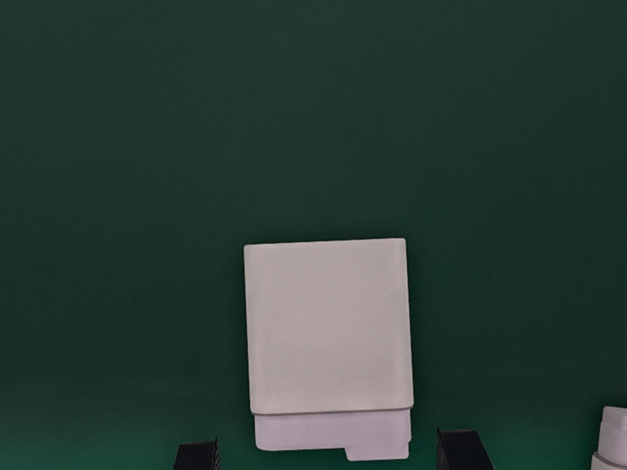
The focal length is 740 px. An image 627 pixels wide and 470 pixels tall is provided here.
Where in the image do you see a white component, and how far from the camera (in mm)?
[347, 369], 179 mm

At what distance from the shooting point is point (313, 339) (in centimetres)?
17.9

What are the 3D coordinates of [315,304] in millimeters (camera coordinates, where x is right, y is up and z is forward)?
(0, -17, 179)

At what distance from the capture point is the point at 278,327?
0.586ft

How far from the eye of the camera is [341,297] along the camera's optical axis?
179 millimetres

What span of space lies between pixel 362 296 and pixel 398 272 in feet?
0.035

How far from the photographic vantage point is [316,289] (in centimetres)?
17.9

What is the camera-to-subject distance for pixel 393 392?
17.9 centimetres

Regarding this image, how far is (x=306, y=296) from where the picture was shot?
179 millimetres

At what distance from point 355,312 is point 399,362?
0.63 inches

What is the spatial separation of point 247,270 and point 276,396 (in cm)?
3.1

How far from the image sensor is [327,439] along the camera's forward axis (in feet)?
0.587

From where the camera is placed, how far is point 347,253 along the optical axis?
0.180m

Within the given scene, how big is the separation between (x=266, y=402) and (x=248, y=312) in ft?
0.072

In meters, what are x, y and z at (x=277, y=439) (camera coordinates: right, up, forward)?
(-0.009, -0.049, 0.179)
